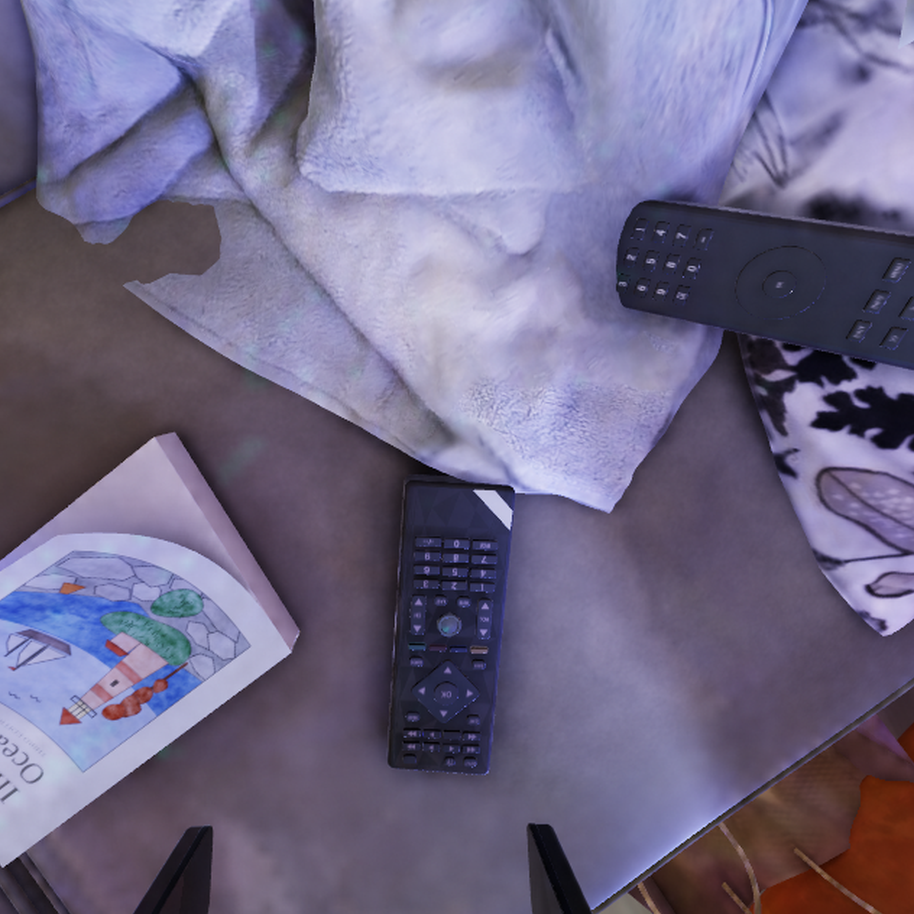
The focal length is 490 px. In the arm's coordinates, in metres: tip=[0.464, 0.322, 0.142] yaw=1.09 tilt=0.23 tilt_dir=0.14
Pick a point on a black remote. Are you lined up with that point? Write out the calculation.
Black remote: at (434, 661)
Going straight down, the gripper lands at: (354, 623)
Gap right in the picture ≈ 0.040 m
Gap up in the picture ≈ -0.013 m
Picture right, in the arm's axes = (cos(yaw), sin(yaw)) = (cos(1.09), sin(1.09)) = (0.462, 0.887)
Picture up, in the arm's axes = (-sin(yaw), cos(yaw)) = (-0.887, 0.462)
Move = gap right × picture right + gap up × picture up = 0.040 × (0.462, 0.887) + (-0.013) × (-0.887, 0.462) = (0.030, 0.029) m
Target = tip + move = (0.464, 0.322) + (0.030, 0.029) = (0.494, 0.351) m
Length of the move = √(0.030² + 0.029²) = 0.042 m
Lined up (within 0.02 m)? 0.042 ≥ 0.02, so no
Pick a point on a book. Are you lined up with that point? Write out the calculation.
Book: at (91, 652)
Going straight down, the gripper lands at: (354, 623)
Gap right in the picture ≈ -0.126 m
Gap up in the picture ≈ 0.000 m
Picture right, in the arm's axes = (cos(yaw), sin(yaw)) = (cos(1.09), sin(1.09)) = (0.462, 0.887)
Picture up, in the arm's axes = (-sin(yaw), cos(yaw)) = (-0.887, 0.462)
Move = gap right × picture right + gap up × picture up = -0.126 × (0.462, 0.887) + 0.000 × (-0.887, 0.462) = (-0.058, -0.112) m
Target = tip + move = (0.464, 0.322) + (-0.058, -0.112) = (0.406, 0.210) m
Length of the move = √((-0.058)² + (-0.112)²) = 0.126 m
Lined up (within 0.02 m)? 0.126 ≥ 0.02, so no
